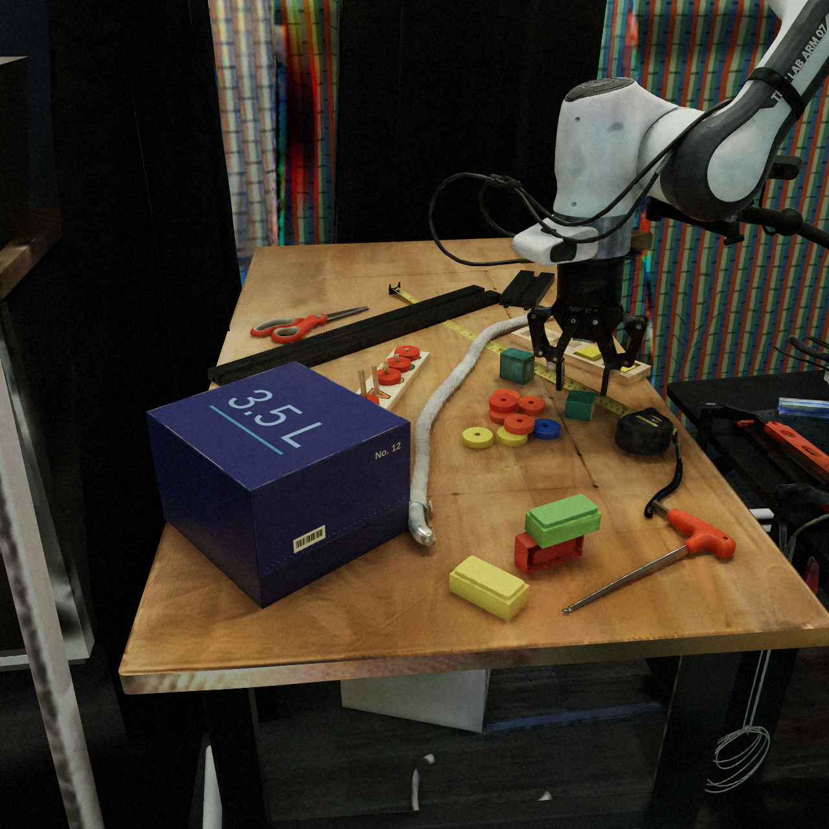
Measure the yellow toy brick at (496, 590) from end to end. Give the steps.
Actual size ≈ 6.8 cm
Endpoints: (454, 568), (524, 605)
Size in the image = √((524 − 454)² + (605 − 568)²) = 79 px
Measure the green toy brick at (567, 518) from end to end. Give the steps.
Actual size ≈ 6.8 cm
Endpoints: (526, 532), (597, 508)
Size in the image = √((597 − 526)² + (532 − 508)²) = 75 px
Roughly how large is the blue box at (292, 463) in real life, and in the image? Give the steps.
Actual size ≈ 24.0 cm
Endpoints: (174, 504), (410, 424)
Size in the image = √((410 − 174)² + (504 − 424)²) = 249 px
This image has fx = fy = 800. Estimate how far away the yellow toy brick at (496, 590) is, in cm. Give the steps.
Distance from the camera = focal length × actual size ÷ size in the image = 800 × 6.8 ÷ 79 = 68.9 cm
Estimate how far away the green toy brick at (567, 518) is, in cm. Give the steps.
Distance from the camera = focal length × actual size ÷ size in the image = 800 × 6.8 ÷ 75 = 72.5 cm
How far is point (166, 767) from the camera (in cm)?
157.2
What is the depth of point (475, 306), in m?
1.330
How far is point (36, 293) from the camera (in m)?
1.522
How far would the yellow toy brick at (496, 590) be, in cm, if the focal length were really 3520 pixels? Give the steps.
Distance from the camera = focal length × actual size ÷ size in the image = 3520 × 6.8 ÷ 79 = 303.0 cm
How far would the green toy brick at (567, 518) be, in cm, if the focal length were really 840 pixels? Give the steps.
Distance from the camera = focal length × actual size ÷ size in the image = 840 × 6.8 ÷ 75 = 76.2 cm
